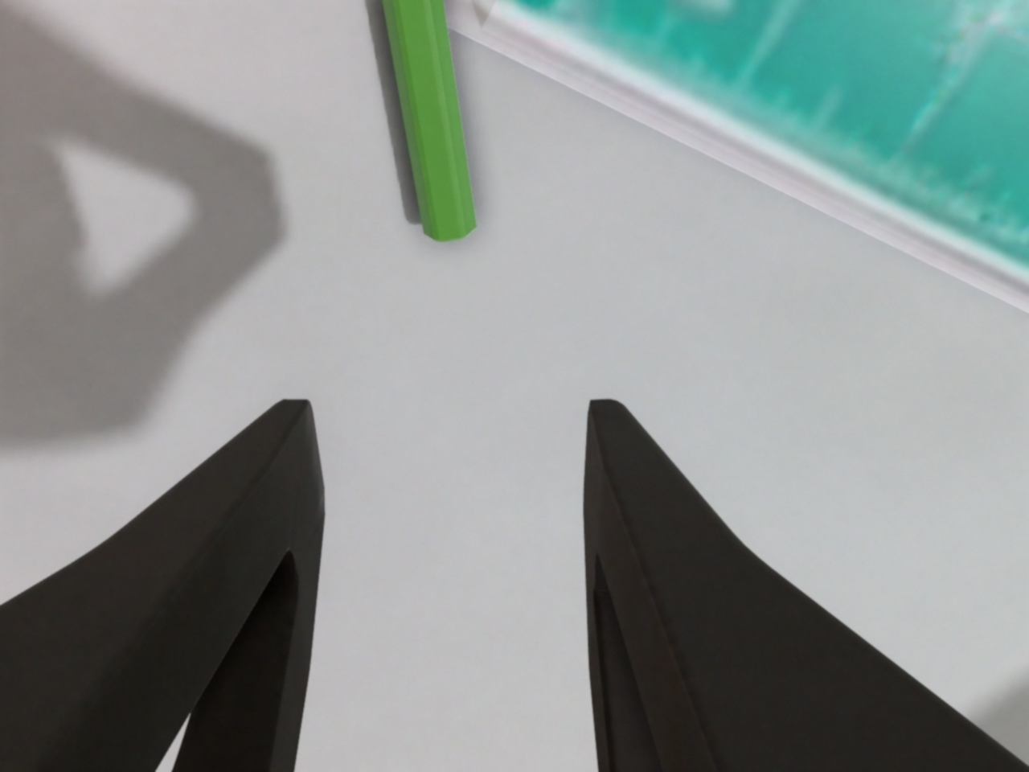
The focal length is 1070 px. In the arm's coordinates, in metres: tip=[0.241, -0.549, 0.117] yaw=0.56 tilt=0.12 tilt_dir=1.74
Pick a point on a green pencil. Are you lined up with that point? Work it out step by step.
Green pencil: at (415, 37)
Going straight down, the gripper lands at: (453, 226)
Gap right in the image ≈ -0.003 m
Gap up in the image ≈ 0.027 m
Image right, in the arm's axes = (cos(yaw), sin(yaw)) = (cos(0.56), sin(0.56)) = (0.847, 0.531)
Image up, in the arm's axes = (-sin(yaw), cos(yaw)) = (-0.531, 0.847)
Move = gap right × image right + gap up × image up = -0.003 × (0.847, 0.531) + 0.027 × (-0.531, 0.847) = (-0.017, 0.021) m
Goal = tip + move = (0.241, -0.549) + (-0.017, 0.021) = (0.224, -0.528) m
Length of the move = √((-0.017)² + 0.021²) = 0.027 m
Lined up (within 0.02 m)? 0.027 ≥ 0.02, so no
